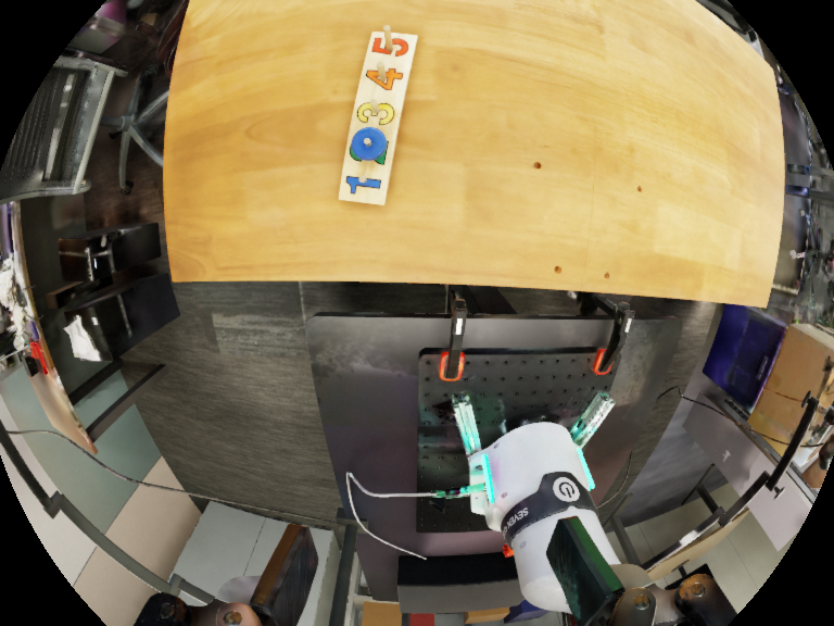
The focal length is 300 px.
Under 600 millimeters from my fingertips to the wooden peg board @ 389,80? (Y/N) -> Y
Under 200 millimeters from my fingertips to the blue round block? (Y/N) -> N
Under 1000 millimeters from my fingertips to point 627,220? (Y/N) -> Y
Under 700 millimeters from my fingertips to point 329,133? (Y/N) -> Y
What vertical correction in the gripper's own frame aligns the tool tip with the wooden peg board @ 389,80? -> up by 312 millimeters
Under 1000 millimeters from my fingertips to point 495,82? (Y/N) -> Y
